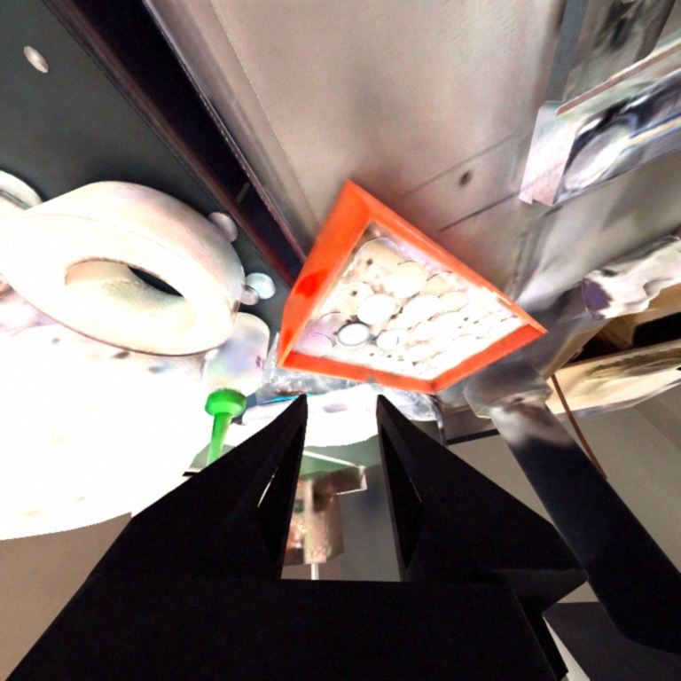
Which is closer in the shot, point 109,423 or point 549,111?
point 549,111

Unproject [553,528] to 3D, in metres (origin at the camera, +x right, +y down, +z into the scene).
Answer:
(0.040, 0.036, 0.038)

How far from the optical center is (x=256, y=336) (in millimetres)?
230

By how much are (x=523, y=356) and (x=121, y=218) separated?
496mm

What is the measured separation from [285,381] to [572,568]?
1.128 ft

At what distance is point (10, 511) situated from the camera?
126 mm

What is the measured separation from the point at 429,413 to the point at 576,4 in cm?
51.3

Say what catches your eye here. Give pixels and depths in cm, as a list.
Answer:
- white tape roll [64, 277]: 12.9 cm
- white rag [650, 266]: 19.2 cm
- orange box [346, 229]: 9.9 cm

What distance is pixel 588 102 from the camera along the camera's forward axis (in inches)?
4.16

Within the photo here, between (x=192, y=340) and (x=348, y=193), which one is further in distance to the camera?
(x=192, y=340)

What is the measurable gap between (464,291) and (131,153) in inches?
9.38

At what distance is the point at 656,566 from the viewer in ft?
0.694

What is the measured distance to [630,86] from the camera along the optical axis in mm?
99

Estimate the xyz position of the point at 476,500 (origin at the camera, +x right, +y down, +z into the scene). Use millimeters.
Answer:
(30, 35, 44)

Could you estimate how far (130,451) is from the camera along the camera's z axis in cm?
16.1

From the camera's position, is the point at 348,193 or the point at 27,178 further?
the point at 27,178

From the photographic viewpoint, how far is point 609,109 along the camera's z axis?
0.099 metres

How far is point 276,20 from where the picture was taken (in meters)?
0.086
